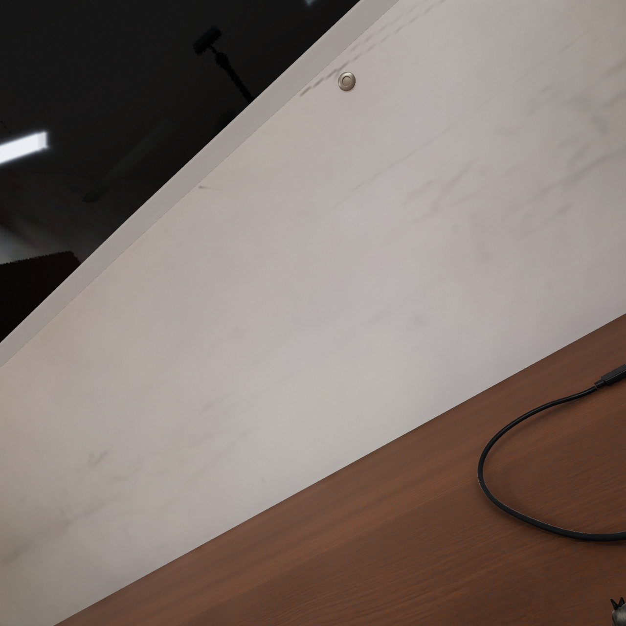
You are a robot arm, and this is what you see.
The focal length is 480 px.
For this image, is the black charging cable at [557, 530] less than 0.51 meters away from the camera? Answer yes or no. Yes.
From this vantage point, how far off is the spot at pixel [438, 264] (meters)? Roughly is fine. 0.47 meters.
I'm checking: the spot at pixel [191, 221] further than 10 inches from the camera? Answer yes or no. Yes.
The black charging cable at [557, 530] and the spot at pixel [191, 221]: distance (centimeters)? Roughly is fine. 43 centimeters.
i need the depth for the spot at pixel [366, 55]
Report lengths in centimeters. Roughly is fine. 45 centimeters.
